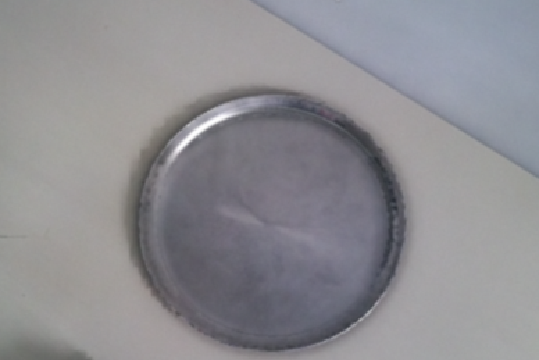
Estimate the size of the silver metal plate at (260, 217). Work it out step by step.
Actual span ≈ 26.2 cm
Edge pixels: (138, 223), (407, 223)
Span in the image = 407 − 138 = 269 px
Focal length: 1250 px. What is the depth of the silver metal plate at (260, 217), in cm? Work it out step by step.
Depth = focal length × actual span ÷ span in the image = 1250 × 26.2 ÷ 269 = 121.7 cm
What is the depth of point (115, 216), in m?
1.238
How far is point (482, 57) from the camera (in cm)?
107.6
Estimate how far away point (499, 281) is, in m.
1.195
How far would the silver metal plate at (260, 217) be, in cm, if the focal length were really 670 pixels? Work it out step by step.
Depth = focal length × actual span ÷ span in the image = 670 × 26.2 ÷ 269 = 65.3 cm
